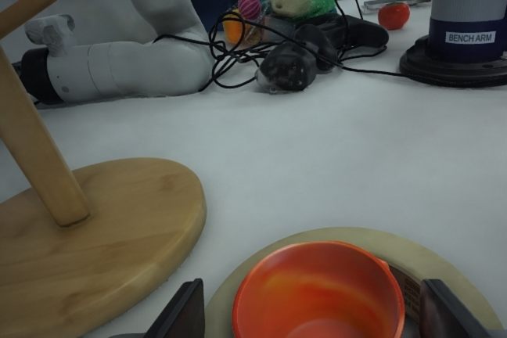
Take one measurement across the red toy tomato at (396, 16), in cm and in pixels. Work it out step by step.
Real span ≈ 5.7 cm
Endpoints: (378, 16), (409, 16)
Apparent span = 409 − 378 = 31 px
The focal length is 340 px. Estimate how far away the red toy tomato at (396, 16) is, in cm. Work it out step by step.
Distance = focal length × real span ÷ apparent span = 340 × 5.7 ÷ 31 = 62.5 cm
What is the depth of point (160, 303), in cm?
18.0
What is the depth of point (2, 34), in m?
0.17
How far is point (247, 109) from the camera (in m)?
0.40
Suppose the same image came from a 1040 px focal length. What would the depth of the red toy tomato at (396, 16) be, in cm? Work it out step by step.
Distance = focal length × real span ÷ apparent span = 1040 × 5.7 ÷ 31 = 191.2 cm
